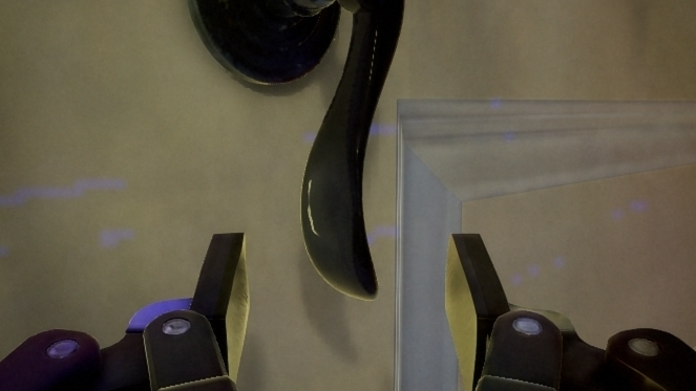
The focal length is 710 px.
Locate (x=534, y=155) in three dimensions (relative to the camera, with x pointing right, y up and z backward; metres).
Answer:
(0.106, 0.023, -0.402)

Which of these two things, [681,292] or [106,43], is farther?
[681,292]

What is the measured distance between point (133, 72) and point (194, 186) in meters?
0.04

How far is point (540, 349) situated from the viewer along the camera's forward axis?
0.12 meters

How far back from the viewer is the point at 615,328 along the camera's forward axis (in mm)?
486

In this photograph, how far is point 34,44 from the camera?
0.19 metres

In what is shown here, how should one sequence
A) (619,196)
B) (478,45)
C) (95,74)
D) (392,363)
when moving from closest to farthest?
(95,74)
(392,363)
(478,45)
(619,196)

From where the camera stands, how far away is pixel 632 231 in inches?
19.32

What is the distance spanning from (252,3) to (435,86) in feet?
0.37

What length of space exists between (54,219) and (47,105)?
32 millimetres

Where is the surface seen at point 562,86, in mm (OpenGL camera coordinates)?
(121, 62, -402)

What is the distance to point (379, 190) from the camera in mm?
298

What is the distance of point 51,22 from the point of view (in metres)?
0.19

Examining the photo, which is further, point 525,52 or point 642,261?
point 642,261

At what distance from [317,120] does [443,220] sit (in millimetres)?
100

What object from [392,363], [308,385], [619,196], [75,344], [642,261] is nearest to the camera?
[75,344]

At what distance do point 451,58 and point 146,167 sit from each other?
0.535ft

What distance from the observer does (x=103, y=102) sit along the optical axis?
0.21 m

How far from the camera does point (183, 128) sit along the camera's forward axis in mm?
227

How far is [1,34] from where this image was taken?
185 mm

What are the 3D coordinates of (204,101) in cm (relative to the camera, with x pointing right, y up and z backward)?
(-4.7, 3.1, -23.2)

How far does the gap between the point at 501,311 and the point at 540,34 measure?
27.6 cm
